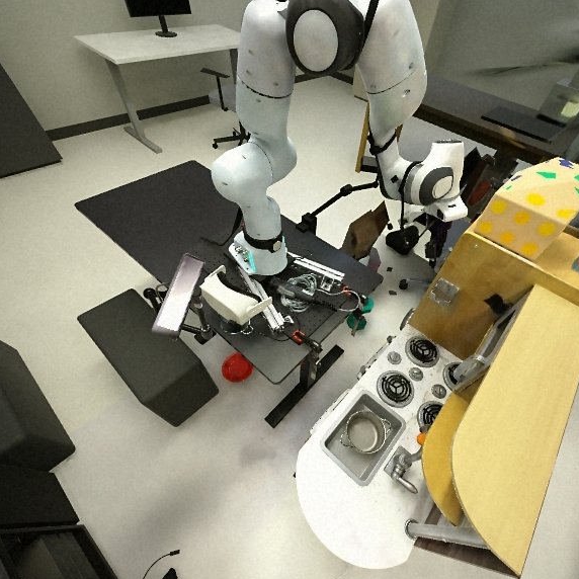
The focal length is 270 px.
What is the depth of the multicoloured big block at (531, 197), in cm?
71.8
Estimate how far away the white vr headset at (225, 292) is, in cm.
81.0
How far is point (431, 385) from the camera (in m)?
0.991
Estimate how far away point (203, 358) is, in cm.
158.0
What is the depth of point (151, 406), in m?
1.091
